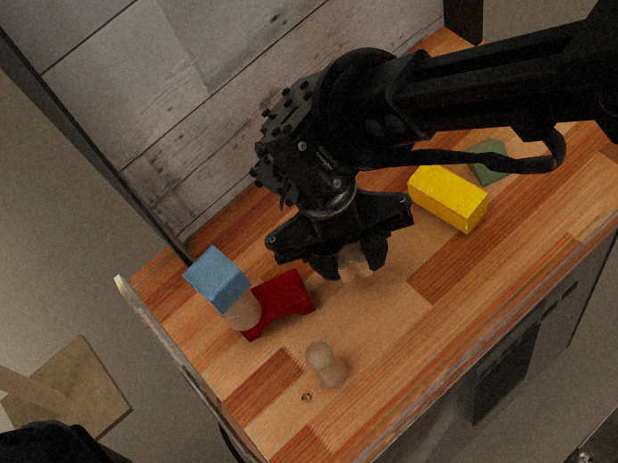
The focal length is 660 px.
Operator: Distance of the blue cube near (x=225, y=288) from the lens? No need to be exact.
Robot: 0.43 meters.
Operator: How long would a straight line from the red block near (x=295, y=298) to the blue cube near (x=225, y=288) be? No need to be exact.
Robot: 0.09 meters.
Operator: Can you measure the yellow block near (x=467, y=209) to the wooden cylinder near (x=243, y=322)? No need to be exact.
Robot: 0.19 meters.
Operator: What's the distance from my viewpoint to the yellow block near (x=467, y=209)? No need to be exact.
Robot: 0.51 meters.
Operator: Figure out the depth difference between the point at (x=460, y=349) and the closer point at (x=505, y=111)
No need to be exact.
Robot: 0.30 meters.
